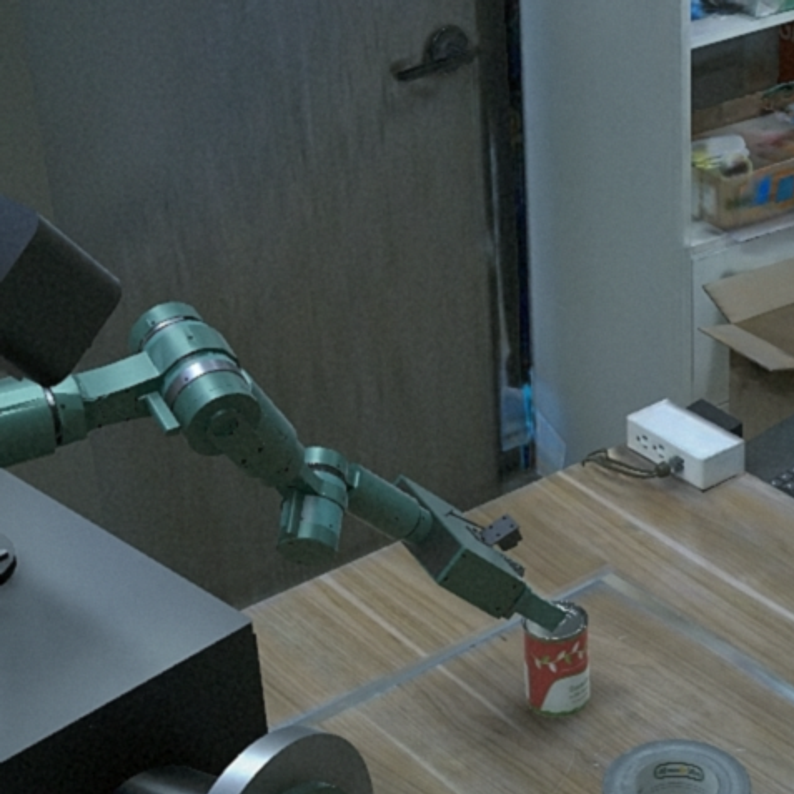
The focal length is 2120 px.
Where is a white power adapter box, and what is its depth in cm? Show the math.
Position in the image: (655, 430)
Opposite edges: (628, 414), (738, 474)
Span in the image = √((738 - 628)² + (474 - 414)²) = 125 px
Real span ≈ 15.7 cm
Distance = focal length · real span / span in the image = 2120 · 15.7 / 125 = 266.3 cm
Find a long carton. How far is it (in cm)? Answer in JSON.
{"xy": [781, 180], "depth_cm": 366.9}
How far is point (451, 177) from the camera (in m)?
3.79
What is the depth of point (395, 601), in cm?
236.0
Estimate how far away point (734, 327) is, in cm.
337.1
